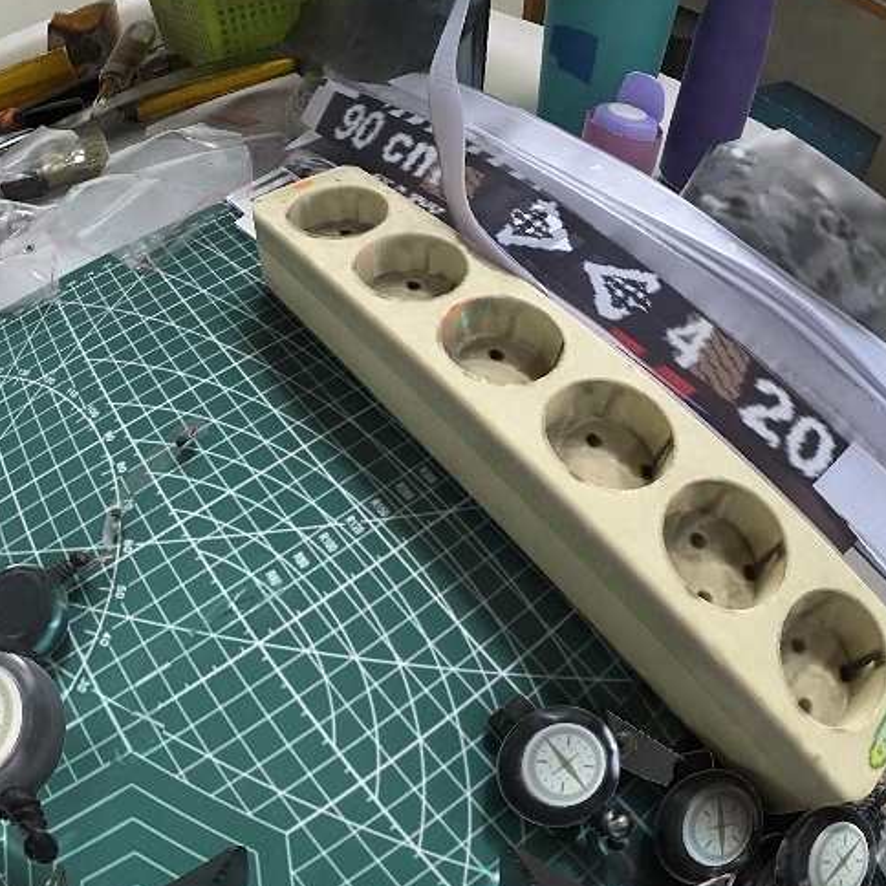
Q: Which lies nearer to the arm's fingertips, the cream power strip at pixel 475,328 or the purple bottle at pixel 696,123?
A: The cream power strip.
Q: Which lies nearer to the arm's fingertips, the clear plastic bag at pixel 138,207 or pixel 515,833?
A: Pixel 515,833.
Q: Looking at this frame, how far are the fingertips from pixel 615,8?
A: Around 13.9 inches.
